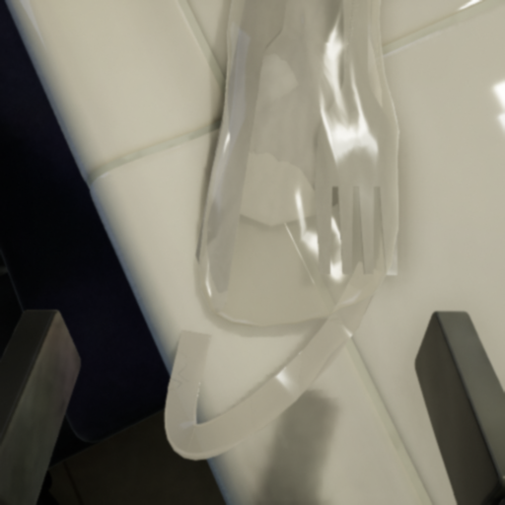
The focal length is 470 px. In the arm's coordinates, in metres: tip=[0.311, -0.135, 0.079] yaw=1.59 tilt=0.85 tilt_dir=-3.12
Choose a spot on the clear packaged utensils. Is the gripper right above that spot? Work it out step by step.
Clear packaged utensils: at (293, 171)
Going straight down, the gripper lands at: (248, 299)
Gap right in the image ≈ 0.013 m
Gap up in the image ≈ 0.036 m
Image right, in the arm's axes = (cos(yaw), sin(yaw)) = (cos(1.59), sin(1.59)) = (-0.019, 1.000)
Image up, in the arm's axes = (-sin(yaw), cos(yaw)) = (-1.000, -0.019)
Move = gap right · image right + gap up · image up = 0.013 · (-0.019, 1.000) + 0.036 · (-1.000, -0.019) = (-0.036, 0.012) m
Target = tip + move = (0.311, -0.135) + (-0.036, 0.012) = (0.275, -0.123) m
Length of the move = √((-0.036)² + 0.012²) = 0.038 m
Lined up (within 0.02 m)? 0.038 ≥ 0.02, so no
